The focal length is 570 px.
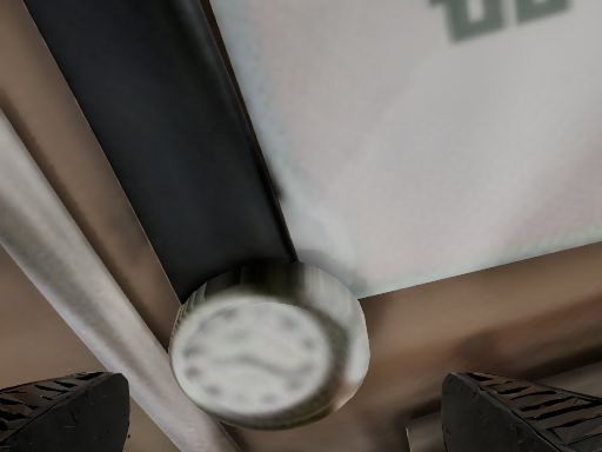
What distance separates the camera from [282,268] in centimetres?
9.3

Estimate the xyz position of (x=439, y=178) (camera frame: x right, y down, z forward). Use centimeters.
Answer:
(2.1, -0.7, 8.8)

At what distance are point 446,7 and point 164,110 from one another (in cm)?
4.1

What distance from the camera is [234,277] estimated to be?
0.092m

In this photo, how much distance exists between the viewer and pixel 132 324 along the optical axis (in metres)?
0.105

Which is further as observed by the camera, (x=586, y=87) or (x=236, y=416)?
(x=236, y=416)

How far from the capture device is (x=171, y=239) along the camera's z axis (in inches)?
3.60

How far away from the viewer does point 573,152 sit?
3.40 inches

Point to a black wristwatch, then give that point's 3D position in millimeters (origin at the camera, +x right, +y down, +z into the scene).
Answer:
(214,239), at (-14, 2, 91)

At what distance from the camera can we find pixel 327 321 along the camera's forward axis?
0.093 m

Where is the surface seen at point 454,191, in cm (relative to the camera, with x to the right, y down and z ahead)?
(2.4, -0.5, 8.9)

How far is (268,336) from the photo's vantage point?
94 millimetres

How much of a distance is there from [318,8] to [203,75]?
18 millimetres

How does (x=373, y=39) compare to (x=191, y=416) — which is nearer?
(x=373, y=39)

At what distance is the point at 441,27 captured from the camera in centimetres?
7.7

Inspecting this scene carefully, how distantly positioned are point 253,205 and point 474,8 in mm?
42
